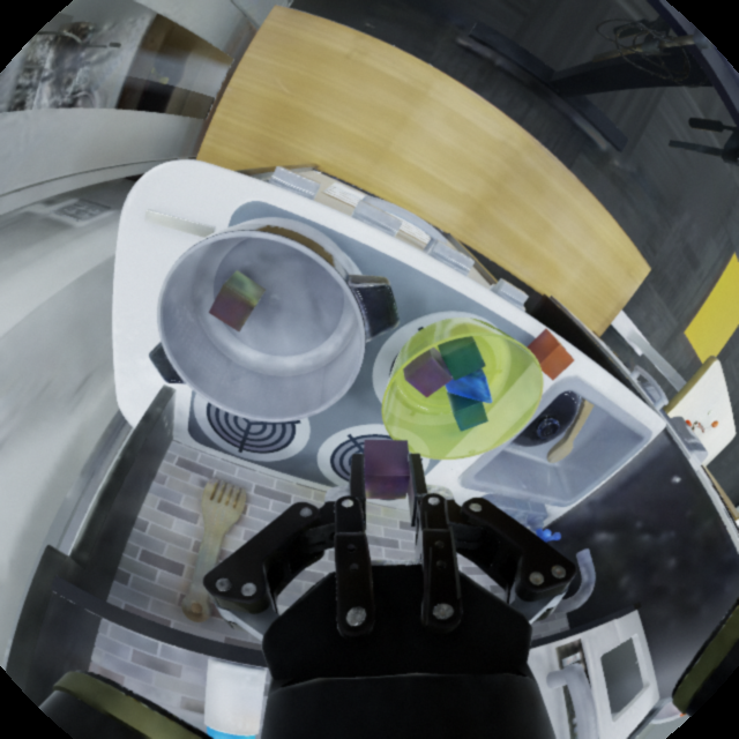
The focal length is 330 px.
The range from the camera to the grey pot at 266,377 is 240mm.
From where the picture was taken, the wooden utensil at 222,498 is about 288mm away.
Between the orange cube at 554,353 and the spot at 174,298, the one more in the foreground is the spot at 174,298.
As far as I can tell, the spot at 278,174 is 216mm from the camera.
In this image, the depth of the spot at 139,132 is roughly 412mm.
The spot at 424,696 lies at roughly 38mm from the camera.
As far as I can tell, the spot at 203,263 is 193mm from the camera.
Going straight from the wooden utensil at 222,498 to the grey pot at 266,377 covers 150mm.
